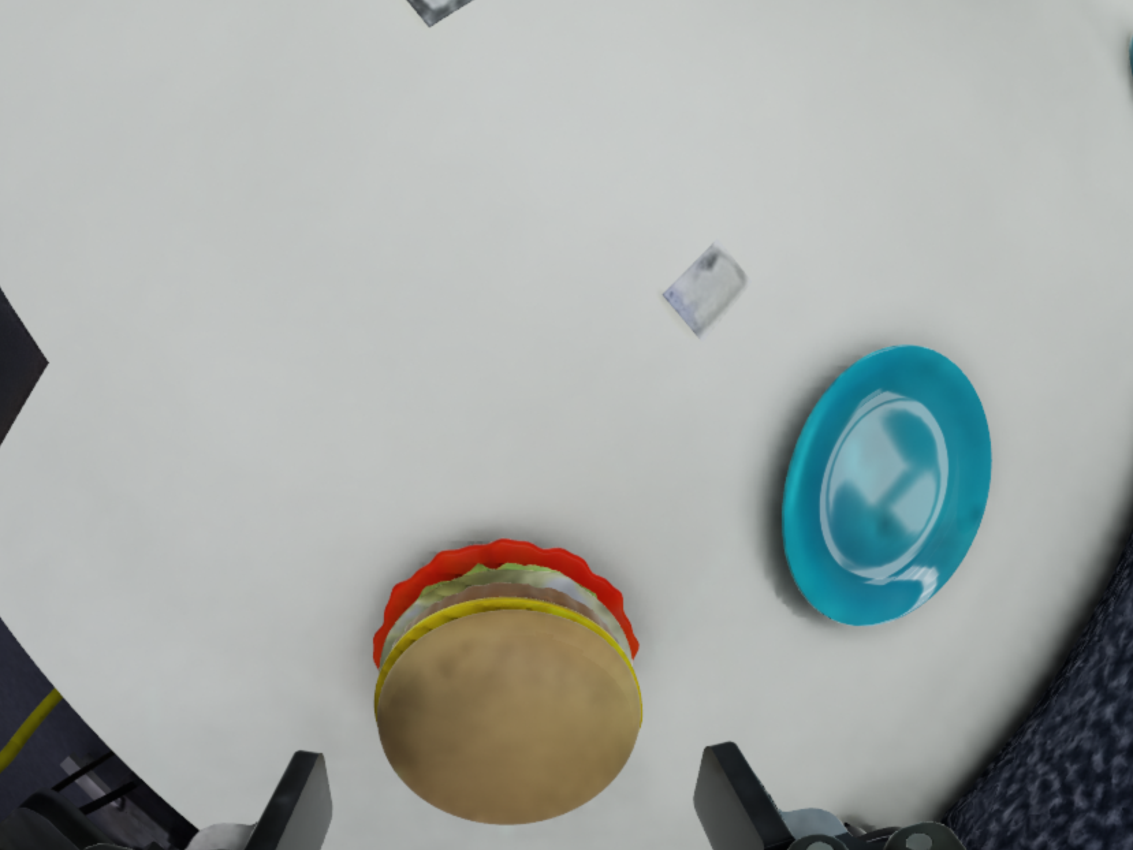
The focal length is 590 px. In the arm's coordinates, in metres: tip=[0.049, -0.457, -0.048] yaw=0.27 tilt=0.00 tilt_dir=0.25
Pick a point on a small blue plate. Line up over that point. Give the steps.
Small blue plate: at (893, 533)
Spot straight below the gripper: (513, 739)
Gap right in the picture ≈ 0.138 m
Gap up in the picture ≈ 0.035 m
Picture right, in the arm's axes = (cos(yaw), sin(yaw)) = (cos(0.27), sin(0.27)) = (0.964, 0.267)
Picture up, in the arm's axes = (-sin(yaw), cos(yaw)) = (-0.267, 0.964)
Move = gap right × picture right + gap up × picture up = 0.138 × (0.964, 0.267) + 0.035 × (-0.267, 0.964) = (0.124, 0.071) m
Goal = tip + move = (0.049, -0.457) + (0.124, 0.071) = (0.173, -0.386) m
Distance to move = √(0.124² + 0.071²) = 0.143 m
Already lined up (within 0.02 m)? 0.143 ≥ 0.02, so no
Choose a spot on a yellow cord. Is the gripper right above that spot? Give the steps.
Yellow cord: at (18, 735)
Spot straight below the gripper: (513, 739)
Gap right in the picture ≈ -0.342 m
Gap up in the picture ≈ -0.174 m
Picture right, in the arm's axes = (cos(yaw), sin(yaw)) = (cos(0.27), sin(0.27)) = (0.964, 0.267)
Picture up, in the arm's axes = (-sin(yaw), cos(yaw)) = (-0.267, 0.964)
Move = gap right × picture right + gap up × picture up = -0.342 × (0.964, 0.267) + (-0.174) × (-0.267, 0.964) = (-0.283, -0.259) m
Goal = tip + move = (0.049, -0.457) + (-0.283, -0.259) = (-0.234, -0.716) m
Distance to move = √((-0.283)² + (-0.259)²) = 0.384 m
Lined up (within 0.02 m)? 0.384 ≥ 0.02, so no
